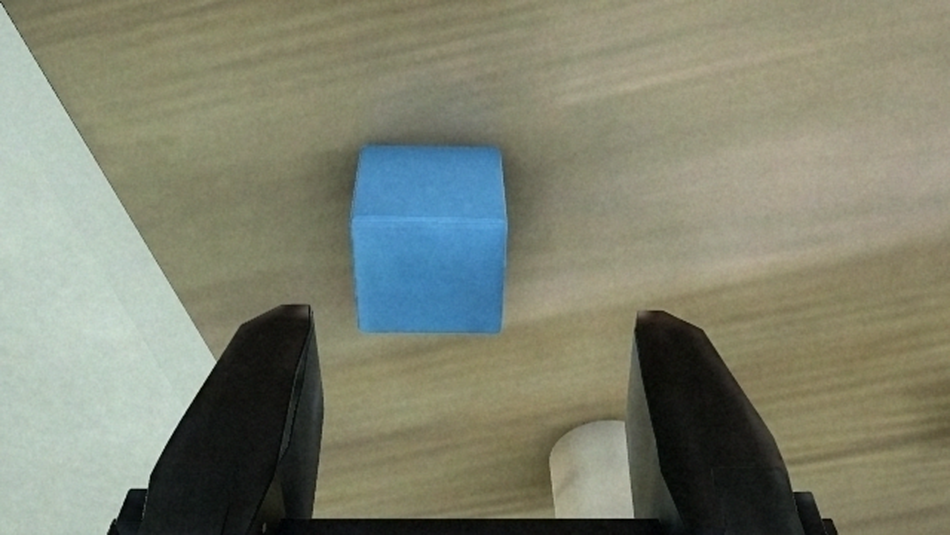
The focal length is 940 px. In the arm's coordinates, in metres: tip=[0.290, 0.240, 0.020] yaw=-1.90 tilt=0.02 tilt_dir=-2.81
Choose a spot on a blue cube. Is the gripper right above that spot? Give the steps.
Blue cube: pixel (437, 248)
Going straight down, the gripper lands at: (472, 269)
Offset right in the picture ≈ -0.007 m
Offset up in the picture ≈ 0.005 m
Picture right, in the arm's axes = (cos(yaw), sin(yaw)) = (cos(-1.90), sin(-1.90)) = (-0.323, -0.946)
Picture up, in the arm's axes = (-sin(yaw), cos(yaw)) = (0.946, -0.323)
Move = offset right × picture right + offset up × picture up = -0.007 × (-0.323, -0.946) + 0.005 × (0.946, -0.323) = (0.007, 0.005) m
Target = tip + move = (0.290, 0.240) + (0.007, 0.005) = (0.297, 0.245) m
Length of the move = √(0.007² + 0.005²) = 0.009 m
Lined up (within 0.02 m)? 0.009 < 0.02, so yes
